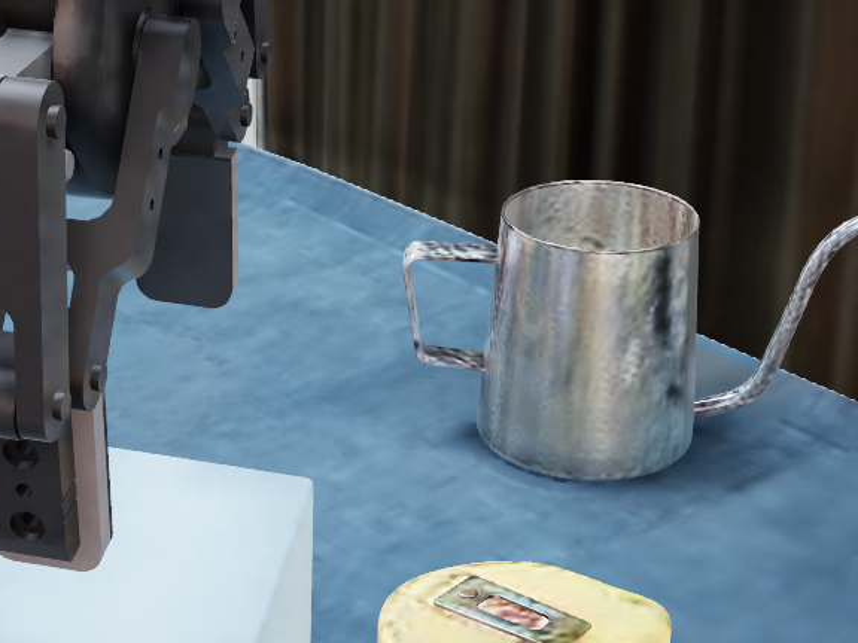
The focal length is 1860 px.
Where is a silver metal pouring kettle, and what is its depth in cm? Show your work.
Position in the image: (557, 408)
Edge pixels: (595, 480), (639, 184)
Size in pixels = √((639 − 595)² + (480 − 184)²) = 299 px
Physical size ≈ 9.8 cm
Distance from the camera = focal length × physical size ÷ size in pixels = 1860 × 9.8 ÷ 299 = 61.0 cm
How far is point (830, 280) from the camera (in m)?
0.71
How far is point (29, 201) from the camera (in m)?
0.27
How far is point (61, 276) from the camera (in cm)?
28.8
